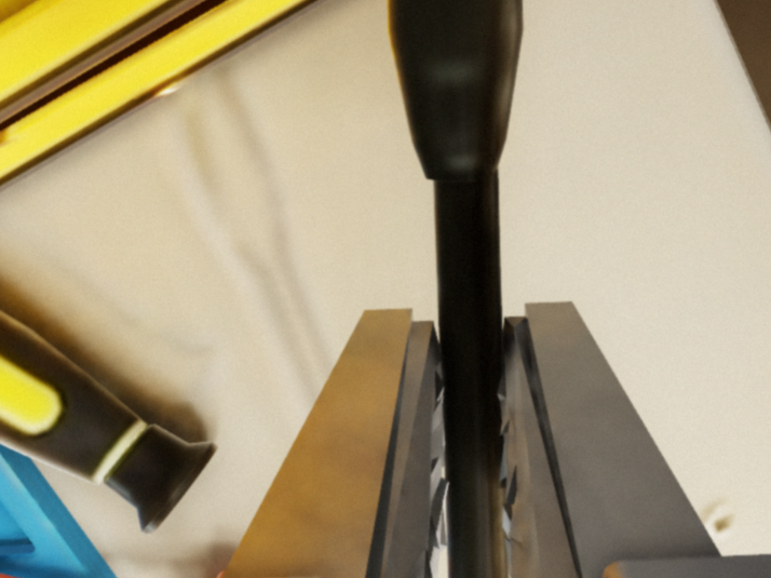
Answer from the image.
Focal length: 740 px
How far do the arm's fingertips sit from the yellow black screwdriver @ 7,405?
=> 87 mm
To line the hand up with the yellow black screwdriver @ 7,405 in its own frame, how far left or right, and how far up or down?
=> left: 72 mm / down: 24 mm
